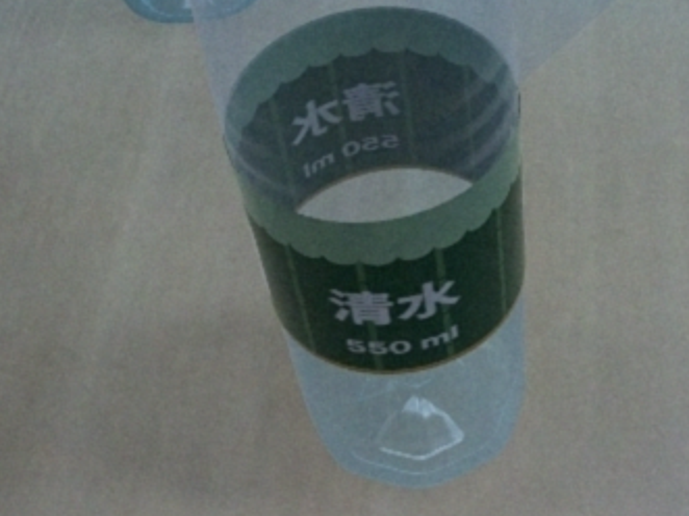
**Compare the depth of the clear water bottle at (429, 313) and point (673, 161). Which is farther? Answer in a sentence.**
Point (673, 161) is farther.

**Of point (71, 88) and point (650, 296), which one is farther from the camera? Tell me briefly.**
Looks like point (71, 88).

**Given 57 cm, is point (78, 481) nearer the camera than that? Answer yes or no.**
Yes.

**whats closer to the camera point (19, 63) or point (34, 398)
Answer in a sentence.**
Point (34, 398) is closest.

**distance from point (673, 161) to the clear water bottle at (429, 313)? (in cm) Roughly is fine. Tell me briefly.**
Around 16 cm.

